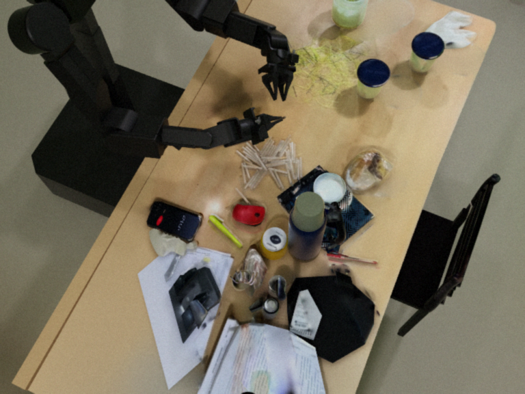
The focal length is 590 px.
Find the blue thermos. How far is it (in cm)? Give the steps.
Location: (306, 245)
Edge pixels: (288, 235), (345, 229)
Apparent span = √((345 - 288)² + (235 - 229)²) = 57 px
Physical span ≈ 15.3 cm
Depth = focal length · physical span / apparent span = 590 · 15.3 / 57 = 158.4 cm
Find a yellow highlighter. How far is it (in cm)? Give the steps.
Location: (213, 219)
Edge pixels: (210, 215), (241, 246)
Apparent span = √((241 - 210)² + (246 - 215)²) = 44 px
Physical span ≈ 13.4 cm
Depth = focal length · physical span / apparent span = 590 · 13.4 / 44 = 179.7 cm
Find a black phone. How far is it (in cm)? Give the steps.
Location: (171, 221)
Edge pixels: (150, 211), (198, 230)
Apparent span = √((198 - 150)² + (230 - 211)²) = 52 px
Physical span ≈ 15.9 cm
Depth = focal length · physical span / apparent span = 590 · 15.9 / 52 = 180.4 cm
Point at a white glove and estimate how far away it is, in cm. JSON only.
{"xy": [447, 24], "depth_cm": 202.8}
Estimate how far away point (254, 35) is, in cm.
184.3
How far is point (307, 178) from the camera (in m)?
1.818
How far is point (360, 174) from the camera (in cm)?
179.0
